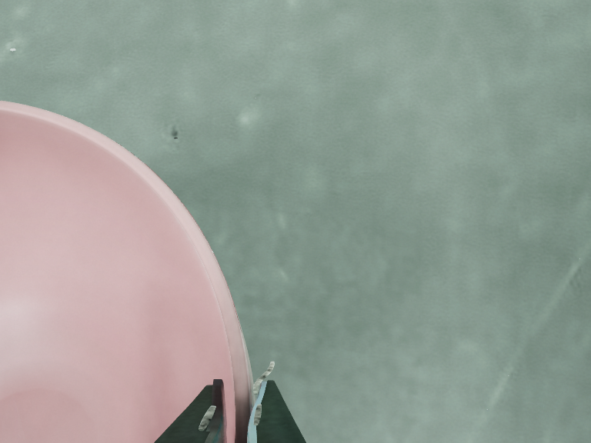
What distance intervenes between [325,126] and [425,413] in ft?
0.483

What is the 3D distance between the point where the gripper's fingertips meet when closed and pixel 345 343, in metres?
0.165

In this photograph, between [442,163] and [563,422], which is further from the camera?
[442,163]

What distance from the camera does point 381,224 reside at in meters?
0.300

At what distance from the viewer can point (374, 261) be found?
0.961 ft

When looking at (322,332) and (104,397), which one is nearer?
(104,397)

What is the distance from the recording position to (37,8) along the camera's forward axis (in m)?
0.380

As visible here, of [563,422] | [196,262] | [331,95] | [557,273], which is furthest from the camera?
[331,95]

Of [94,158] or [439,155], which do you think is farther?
[439,155]

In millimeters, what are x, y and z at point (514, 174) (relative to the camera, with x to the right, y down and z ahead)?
(104, -22, 305)

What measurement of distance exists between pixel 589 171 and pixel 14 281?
0.252 metres

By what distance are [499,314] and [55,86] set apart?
261mm

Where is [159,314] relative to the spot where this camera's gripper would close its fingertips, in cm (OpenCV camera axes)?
(-2.7, -0.9, 5.4)

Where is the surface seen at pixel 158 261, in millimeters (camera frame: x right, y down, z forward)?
(-35, 10, 162)

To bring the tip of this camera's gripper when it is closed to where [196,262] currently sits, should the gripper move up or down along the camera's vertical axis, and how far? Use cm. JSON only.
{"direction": "up", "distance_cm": 2.5}

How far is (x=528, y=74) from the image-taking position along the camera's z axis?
1.075ft

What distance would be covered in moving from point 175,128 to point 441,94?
0.139 m

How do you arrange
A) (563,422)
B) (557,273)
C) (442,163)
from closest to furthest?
(563,422) → (557,273) → (442,163)

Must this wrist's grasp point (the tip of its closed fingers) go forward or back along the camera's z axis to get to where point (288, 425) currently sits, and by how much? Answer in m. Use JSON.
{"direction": "back", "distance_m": 0.020}

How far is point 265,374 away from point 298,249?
0.184 metres

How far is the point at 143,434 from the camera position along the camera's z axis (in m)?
0.173

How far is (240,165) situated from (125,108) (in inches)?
2.95

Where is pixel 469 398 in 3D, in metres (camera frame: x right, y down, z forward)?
(0.072, 0.073, 0.264)

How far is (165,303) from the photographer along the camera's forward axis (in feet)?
0.550

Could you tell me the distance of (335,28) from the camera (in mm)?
352

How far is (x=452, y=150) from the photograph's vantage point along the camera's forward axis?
0.313 meters

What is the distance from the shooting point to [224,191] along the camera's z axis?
0.316m
